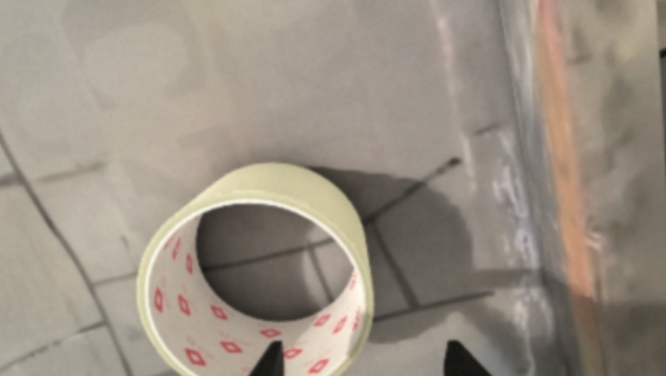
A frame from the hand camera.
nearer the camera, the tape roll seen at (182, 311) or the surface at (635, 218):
The surface at (635, 218).
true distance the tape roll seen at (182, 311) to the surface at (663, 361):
19.4 centimeters.
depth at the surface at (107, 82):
17.3 centimeters.
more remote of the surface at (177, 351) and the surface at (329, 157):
The surface at (329, 157).
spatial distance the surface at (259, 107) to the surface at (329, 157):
3.7 centimeters.
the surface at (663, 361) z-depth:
15.5 centimeters.
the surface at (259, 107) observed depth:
17.4 centimeters.
